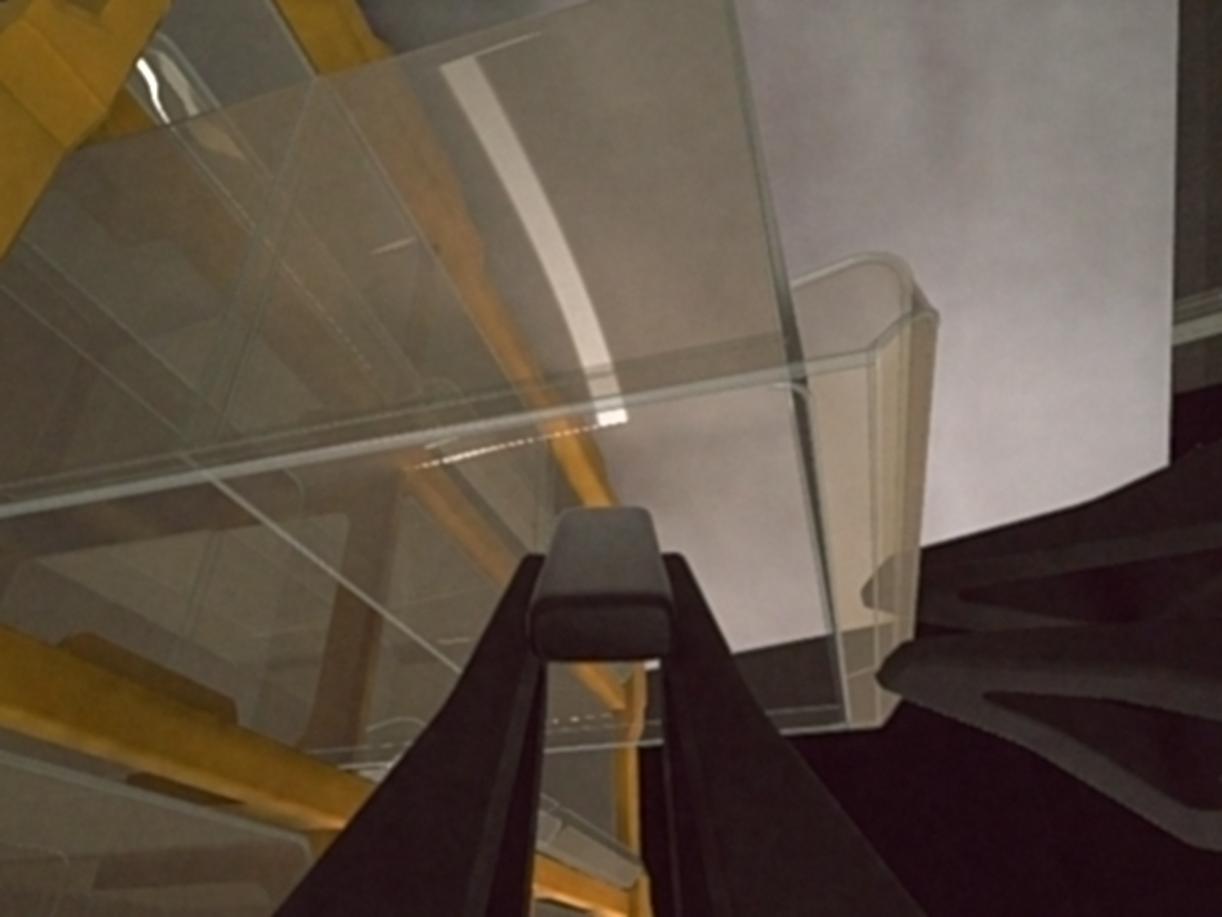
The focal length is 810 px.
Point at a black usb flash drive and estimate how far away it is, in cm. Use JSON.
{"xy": [604, 595], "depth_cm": 9.8}
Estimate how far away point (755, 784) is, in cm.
7.8
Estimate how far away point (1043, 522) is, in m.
0.129
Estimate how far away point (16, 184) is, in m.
0.119
